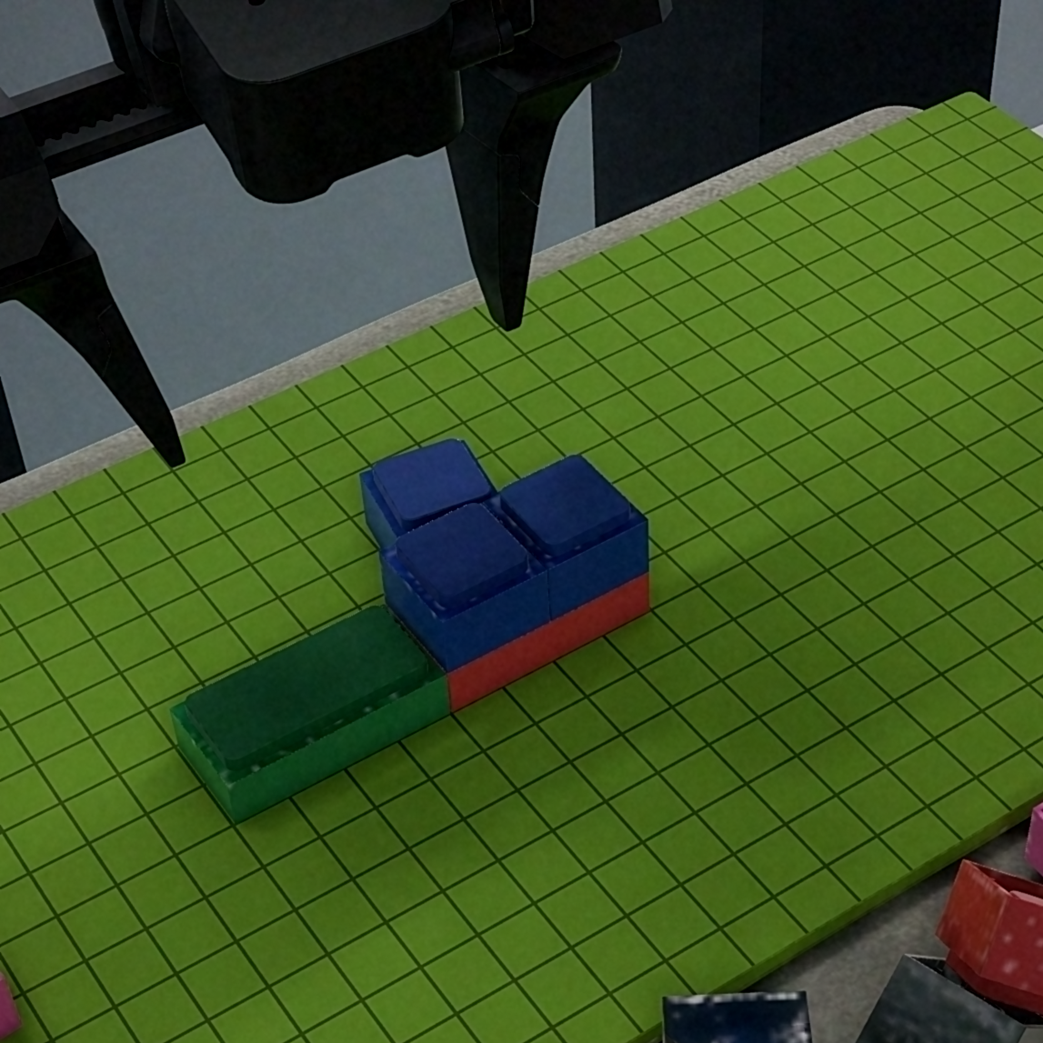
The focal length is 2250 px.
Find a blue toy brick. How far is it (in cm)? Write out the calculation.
Location: (475, 563)
Edge pixels: (432, 520), (497, 648)
Apparent span = sqrt((497 - 432)^2 + (648 - 520)^2) = 144 px
True span ≈ 3.7 cm
Depth = focal length * true span / apparent span = 2250 * 3.7 / 144 = 57.8 cm
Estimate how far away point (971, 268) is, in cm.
71.7
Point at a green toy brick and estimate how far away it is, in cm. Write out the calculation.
Location: (288, 718)
Edge pixels: (194, 768), (424, 649)
Apparent span = sqrt((424 - 194)^2 + (768 - 649)^2) = 259 px
True span ≈ 6.5 cm
Depth = focal length * true span / apparent span = 2250 * 6.5 / 259 = 56.5 cm
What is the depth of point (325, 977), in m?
0.53
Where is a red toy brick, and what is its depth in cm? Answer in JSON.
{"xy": [462, 679], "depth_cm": 58.4}
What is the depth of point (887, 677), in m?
0.59
